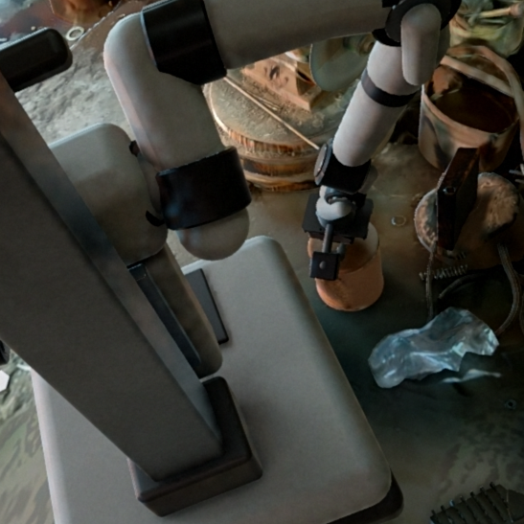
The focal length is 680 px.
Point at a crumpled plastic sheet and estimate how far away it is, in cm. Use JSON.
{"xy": [457, 339], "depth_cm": 111.3}
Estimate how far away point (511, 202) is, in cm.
113.9
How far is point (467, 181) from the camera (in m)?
1.12
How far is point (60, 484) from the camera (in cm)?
99.9
